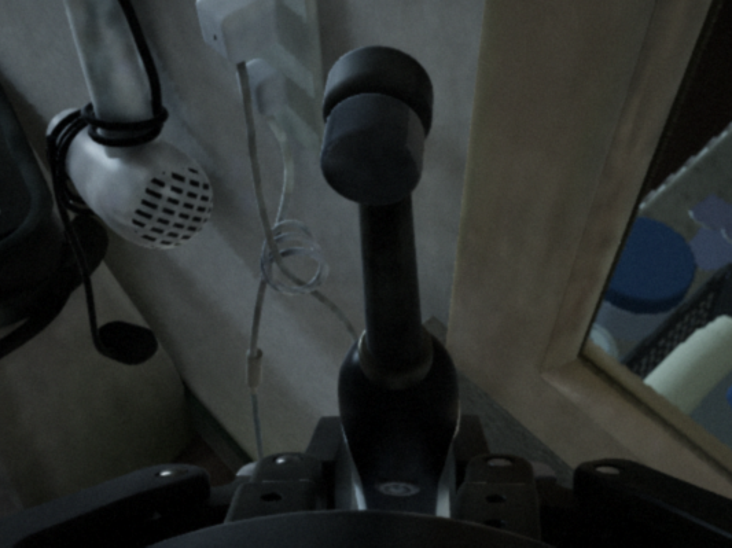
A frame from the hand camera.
Query: For alignment with the hair dryer @ x=120, y=136, how should the TCP move across and up or down in its own frame? Measure in mm.
Result: left 207 millimetres, up 115 millimetres
Query: How far left or right should I steer the arm to line up with the cord @ x=256, y=367? Measure in mm.
Result: left 108 millimetres
Query: tcp to the cord @ x=256, y=367 along the approach axis, how far
Measure in mm.
Result: 348 millimetres
Query: Distance of the hair dryer @ x=120, y=136 from the lens? Measure in mm.
Result: 550 millimetres
